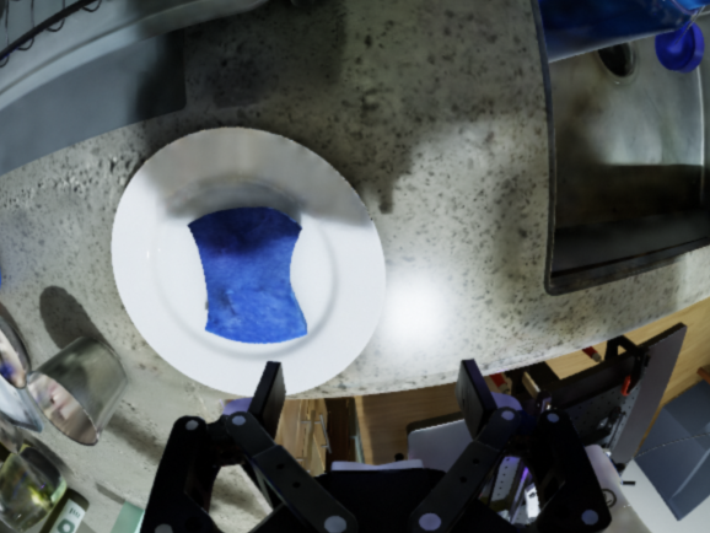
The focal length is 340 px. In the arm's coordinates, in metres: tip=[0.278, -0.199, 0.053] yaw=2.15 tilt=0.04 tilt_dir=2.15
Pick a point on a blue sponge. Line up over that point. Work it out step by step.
Blue sponge: at (235, 263)
Where the gripper would land: (362, 297)
Offset right in the image ≈ -0.089 m
Offset up in the image ≈ 0.030 m
Image right, in the arm's axes = (cos(yaw), sin(yaw)) = (cos(2.15), sin(2.15)) = (-0.547, 0.837)
Image up, in the arm's axes = (-sin(yaw), cos(yaw)) = (-0.837, -0.547)
Move = offset right × image right + offset up × image up = -0.089 × (-0.547, 0.837) + 0.030 × (-0.837, -0.547) = (0.024, -0.091) m
Goal = tip + move = (0.278, -0.199) + (0.024, -0.091) = (0.302, -0.290) m
Distance to move = √(0.024² + (-0.091)²) = 0.094 m
Lined up already (within 0.02 m)? 0.094 ≥ 0.02, so no
